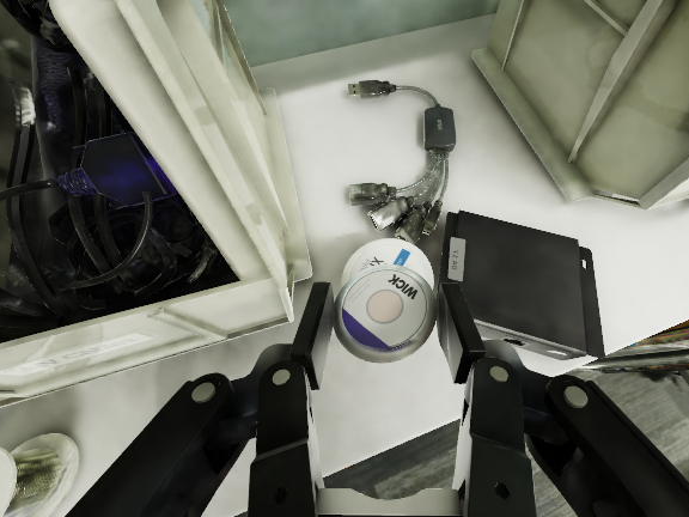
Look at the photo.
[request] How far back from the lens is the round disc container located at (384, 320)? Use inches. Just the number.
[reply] 4.5
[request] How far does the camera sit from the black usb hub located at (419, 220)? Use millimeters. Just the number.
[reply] 215
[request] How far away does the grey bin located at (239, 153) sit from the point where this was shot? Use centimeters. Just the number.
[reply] 14.9
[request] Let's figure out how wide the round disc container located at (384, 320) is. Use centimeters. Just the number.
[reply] 4.5
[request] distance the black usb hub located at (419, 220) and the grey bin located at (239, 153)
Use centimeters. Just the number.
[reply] 13.0
